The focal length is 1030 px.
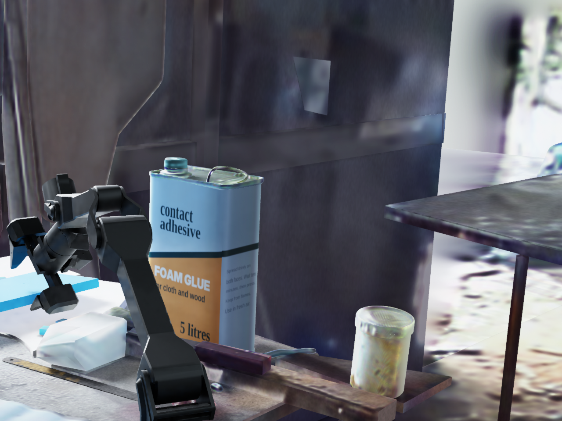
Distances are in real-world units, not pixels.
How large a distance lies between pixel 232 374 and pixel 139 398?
33.1 centimetres

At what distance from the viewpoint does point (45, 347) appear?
5.353 feet

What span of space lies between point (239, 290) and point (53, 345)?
1.029ft

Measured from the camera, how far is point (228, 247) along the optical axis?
1.664 metres

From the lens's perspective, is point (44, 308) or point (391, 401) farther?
point (44, 308)

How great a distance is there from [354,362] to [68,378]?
44.7 centimetres

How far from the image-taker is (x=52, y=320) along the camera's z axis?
1.848 metres

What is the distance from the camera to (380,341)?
1.525m

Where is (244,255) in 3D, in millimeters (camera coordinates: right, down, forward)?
(-61, 75, 1702)

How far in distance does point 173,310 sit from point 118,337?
103 mm

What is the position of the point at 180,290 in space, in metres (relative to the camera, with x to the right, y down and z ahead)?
(-0.168, 0.134, 1.716)

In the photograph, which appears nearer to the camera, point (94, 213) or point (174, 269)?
point (94, 213)

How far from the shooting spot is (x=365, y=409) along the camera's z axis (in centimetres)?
149.0

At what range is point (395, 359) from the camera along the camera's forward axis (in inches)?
60.47

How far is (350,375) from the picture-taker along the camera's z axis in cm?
162.5

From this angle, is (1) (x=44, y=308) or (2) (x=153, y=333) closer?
(2) (x=153, y=333)

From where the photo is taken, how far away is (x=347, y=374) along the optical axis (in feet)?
5.344
